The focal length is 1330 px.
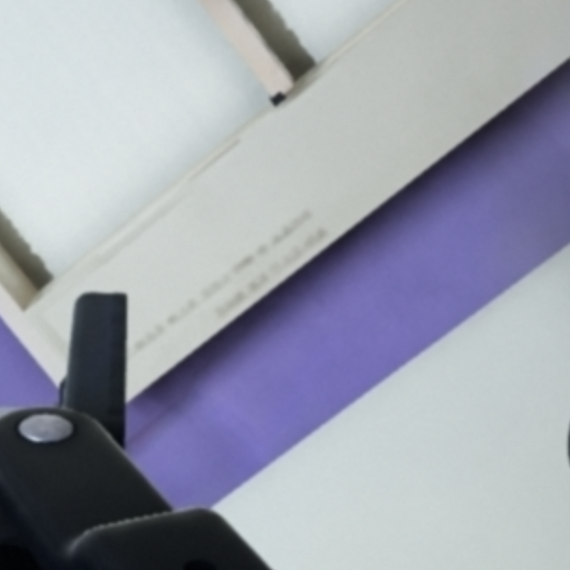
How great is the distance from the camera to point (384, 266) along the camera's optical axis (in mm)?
361

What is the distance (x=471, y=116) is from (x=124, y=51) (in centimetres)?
9.0

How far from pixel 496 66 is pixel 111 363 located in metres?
0.205

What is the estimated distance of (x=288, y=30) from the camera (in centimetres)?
34.3

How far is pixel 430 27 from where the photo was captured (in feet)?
1.057

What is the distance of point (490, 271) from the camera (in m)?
0.361

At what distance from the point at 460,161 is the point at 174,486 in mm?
120

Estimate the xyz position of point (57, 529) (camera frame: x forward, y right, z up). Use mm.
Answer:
(104, -18, -20)

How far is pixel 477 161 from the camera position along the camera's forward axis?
355mm

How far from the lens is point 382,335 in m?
0.365

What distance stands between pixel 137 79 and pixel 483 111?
3.47 inches

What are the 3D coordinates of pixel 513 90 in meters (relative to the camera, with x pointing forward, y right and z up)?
(0.326, 0.054, 0.046)

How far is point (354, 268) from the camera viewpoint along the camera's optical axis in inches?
14.20

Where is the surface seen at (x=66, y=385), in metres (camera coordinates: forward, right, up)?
(0.138, -0.023, -0.011)

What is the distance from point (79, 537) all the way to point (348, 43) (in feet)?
0.800

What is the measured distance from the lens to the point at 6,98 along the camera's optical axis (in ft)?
1.133

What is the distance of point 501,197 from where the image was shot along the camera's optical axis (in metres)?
0.357
